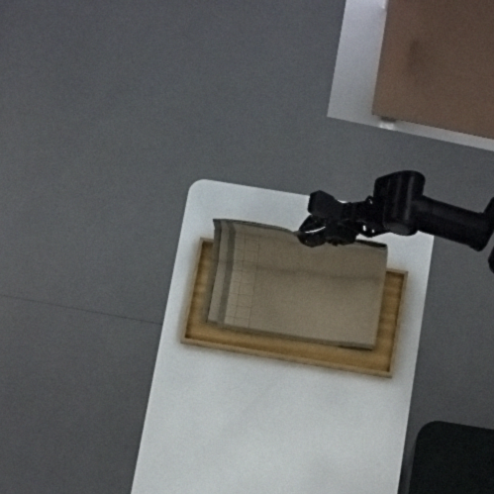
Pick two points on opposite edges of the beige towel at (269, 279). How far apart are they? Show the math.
Real span ~ 41.4 cm
Endpoints: (209, 270), (382, 298)
Span in the image = sqrt((382 - 209)**2 + (298 - 270)**2) = 175 px
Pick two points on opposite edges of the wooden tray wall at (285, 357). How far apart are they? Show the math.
Real span ~ 49.3 cm
Endpoints: (182, 340), (391, 375)
Span in the image = sqrt((391 - 182)**2 + (375 - 340)**2) = 212 px
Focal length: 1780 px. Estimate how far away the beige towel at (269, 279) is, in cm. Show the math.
Depth = focal length * real span / span in the image = 1780 * 41.4 / 175 = 421.1 cm
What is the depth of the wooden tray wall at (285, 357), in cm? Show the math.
Depth = focal length * real span / span in the image = 1780 * 49.3 / 212 = 413.9 cm
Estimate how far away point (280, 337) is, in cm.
416.6
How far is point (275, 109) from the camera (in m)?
5.22
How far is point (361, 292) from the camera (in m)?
4.19
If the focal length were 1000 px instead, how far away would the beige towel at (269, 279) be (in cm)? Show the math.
Depth = focal length * real span / span in the image = 1000 * 41.4 / 175 = 236.6 cm
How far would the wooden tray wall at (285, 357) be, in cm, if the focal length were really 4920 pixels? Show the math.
Depth = focal length * real span / span in the image = 4920 * 49.3 / 212 = 1144.1 cm
